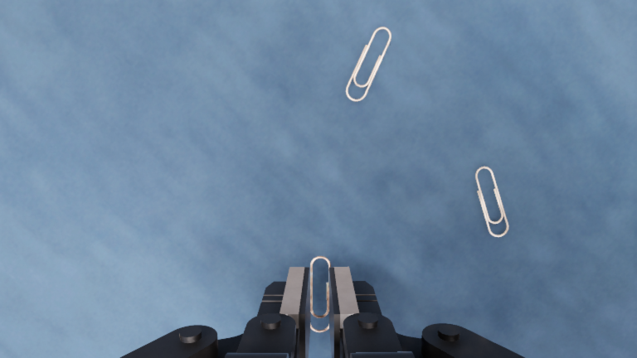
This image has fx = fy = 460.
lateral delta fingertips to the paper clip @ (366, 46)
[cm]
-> Right: 1.6 centimetres.
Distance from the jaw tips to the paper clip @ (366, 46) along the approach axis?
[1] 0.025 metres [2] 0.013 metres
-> [1] 0.025 metres
